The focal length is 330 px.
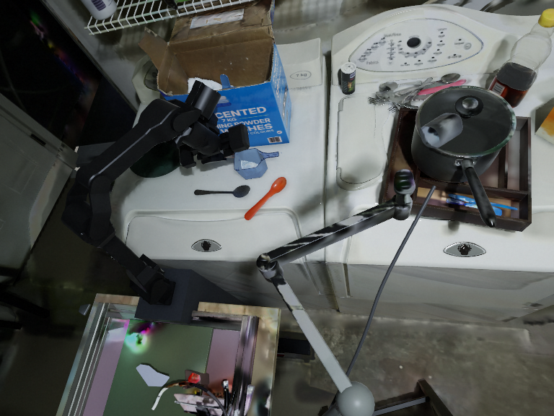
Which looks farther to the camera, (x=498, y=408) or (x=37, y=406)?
(x=37, y=406)

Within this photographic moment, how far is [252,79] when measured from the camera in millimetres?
991

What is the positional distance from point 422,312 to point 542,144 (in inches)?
32.06

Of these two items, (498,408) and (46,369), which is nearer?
(498,408)

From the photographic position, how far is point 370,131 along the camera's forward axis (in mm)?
951

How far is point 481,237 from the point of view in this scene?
803 mm

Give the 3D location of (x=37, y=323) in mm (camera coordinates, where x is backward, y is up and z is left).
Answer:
(-1941, -676, 1401)

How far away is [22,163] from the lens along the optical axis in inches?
75.66

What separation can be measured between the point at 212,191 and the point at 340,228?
1.937 feet

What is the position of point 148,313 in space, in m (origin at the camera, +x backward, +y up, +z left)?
(-0.906, -0.288, 0.349)

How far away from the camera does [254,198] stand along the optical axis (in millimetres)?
950

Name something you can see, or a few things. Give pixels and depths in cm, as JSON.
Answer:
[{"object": "grey saucepan", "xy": [432, 162], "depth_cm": 74.4}, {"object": "blue scoop", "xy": [249, 157], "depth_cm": 97.4}, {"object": "orange spoon", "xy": [280, 181], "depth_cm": 94.5}, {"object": "bottle", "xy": [534, 48], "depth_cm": 74.7}]

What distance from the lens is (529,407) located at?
1.311 meters

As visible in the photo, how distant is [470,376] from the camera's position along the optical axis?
139.4 cm

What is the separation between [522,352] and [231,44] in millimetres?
1632

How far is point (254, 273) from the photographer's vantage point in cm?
107.8

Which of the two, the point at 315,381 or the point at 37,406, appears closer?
the point at 315,381

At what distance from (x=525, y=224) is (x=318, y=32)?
100.4 centimetres
